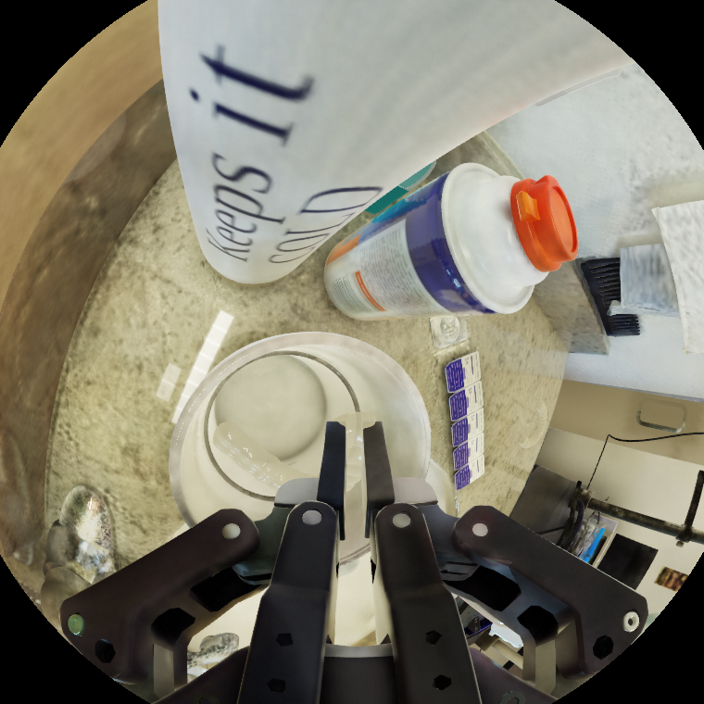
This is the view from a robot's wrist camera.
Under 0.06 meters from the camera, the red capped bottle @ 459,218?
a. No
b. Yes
a

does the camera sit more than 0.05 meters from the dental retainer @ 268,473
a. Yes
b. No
a

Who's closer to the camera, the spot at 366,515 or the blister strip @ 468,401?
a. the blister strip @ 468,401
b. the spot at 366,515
b

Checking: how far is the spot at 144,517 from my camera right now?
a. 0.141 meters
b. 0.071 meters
a

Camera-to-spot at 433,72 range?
0.018 meters

